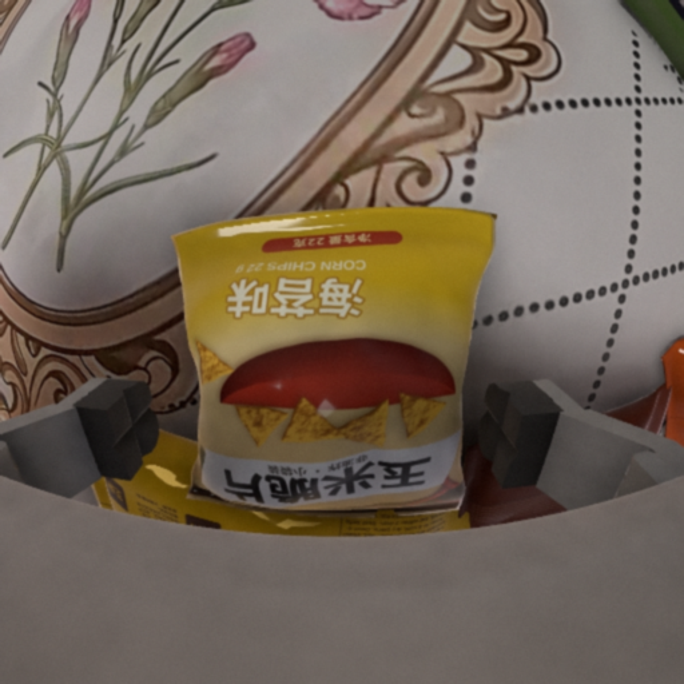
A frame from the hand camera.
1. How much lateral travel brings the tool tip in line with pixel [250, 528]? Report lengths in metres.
0.022 metres to the left
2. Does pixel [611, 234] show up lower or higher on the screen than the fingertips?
Higher
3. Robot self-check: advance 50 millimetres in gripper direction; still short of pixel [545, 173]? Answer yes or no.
No
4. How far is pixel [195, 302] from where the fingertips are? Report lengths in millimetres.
About 36 millimetres
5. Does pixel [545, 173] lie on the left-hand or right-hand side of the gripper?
Right
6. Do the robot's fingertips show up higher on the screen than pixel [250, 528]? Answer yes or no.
Yes
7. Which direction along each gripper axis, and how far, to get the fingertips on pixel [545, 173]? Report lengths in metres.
0.064 metres to the right, 0.058 metres up, 0.023 metres forward
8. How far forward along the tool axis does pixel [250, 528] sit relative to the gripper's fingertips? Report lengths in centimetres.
About 0.6 centimetres
